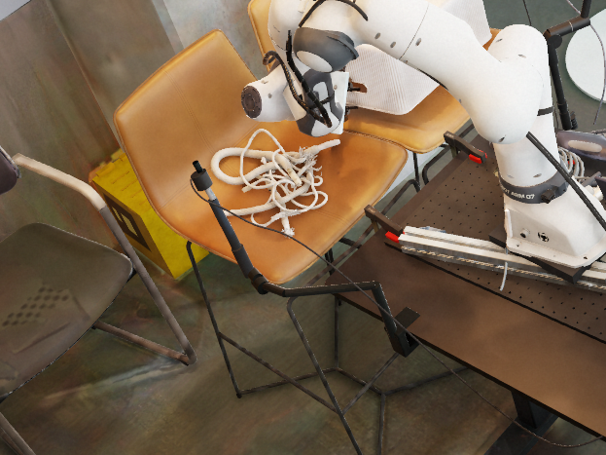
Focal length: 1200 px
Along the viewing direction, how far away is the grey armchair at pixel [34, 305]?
3.07 m
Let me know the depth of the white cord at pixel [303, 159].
2.72 m
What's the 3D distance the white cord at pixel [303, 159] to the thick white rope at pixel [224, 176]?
0.20 m
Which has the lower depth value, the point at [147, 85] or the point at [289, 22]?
the point at [289, 22]
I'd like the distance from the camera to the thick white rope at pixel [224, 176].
2.78 m
